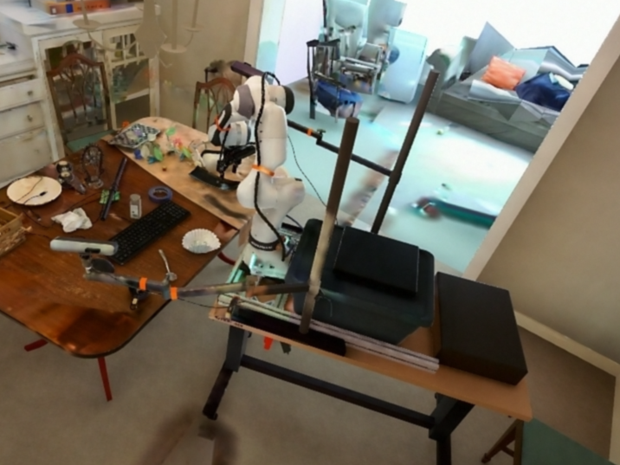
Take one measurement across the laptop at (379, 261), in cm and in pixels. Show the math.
Actual size ≈ 29.9 cm
Endpoints: (338, 249), (418, 272)
Apparent size = √((418 - 338)² + (272 - 249)²) = 83 px
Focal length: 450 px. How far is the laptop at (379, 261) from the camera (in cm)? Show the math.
Depth = focal length × actual size / apparent size = 450 × 29.9 / 83 = 162.1 cm
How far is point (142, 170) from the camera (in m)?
2.312
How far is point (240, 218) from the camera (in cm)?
212.7
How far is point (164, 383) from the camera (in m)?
2.269
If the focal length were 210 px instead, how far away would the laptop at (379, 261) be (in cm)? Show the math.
Depth = focal length × actual size / apparent size = 210 × 29.9 / 83 = 75.7 cm
